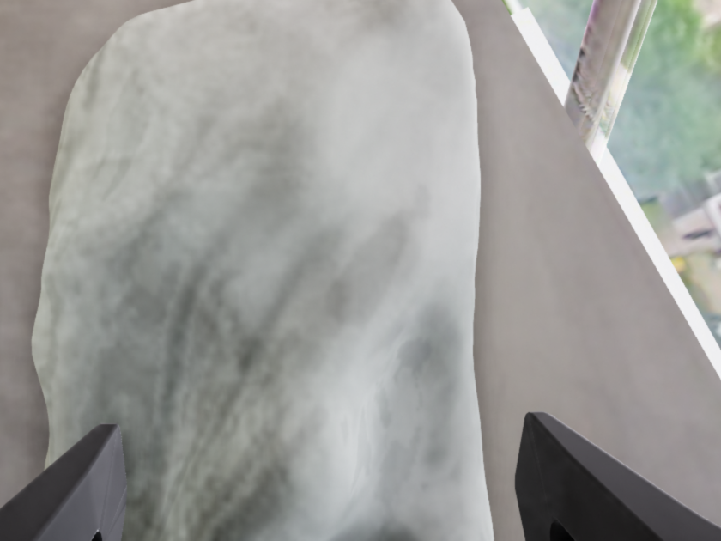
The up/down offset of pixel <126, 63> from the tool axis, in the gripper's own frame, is 1.7 in up.
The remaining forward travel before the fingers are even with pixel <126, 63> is 2.1 in.
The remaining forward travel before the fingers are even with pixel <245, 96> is 1.7 in.
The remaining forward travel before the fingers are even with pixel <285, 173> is 1.3 in.
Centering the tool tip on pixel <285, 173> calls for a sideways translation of 0.2 in left.
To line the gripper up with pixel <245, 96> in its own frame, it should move 0.5 in left and 1.6 in up.
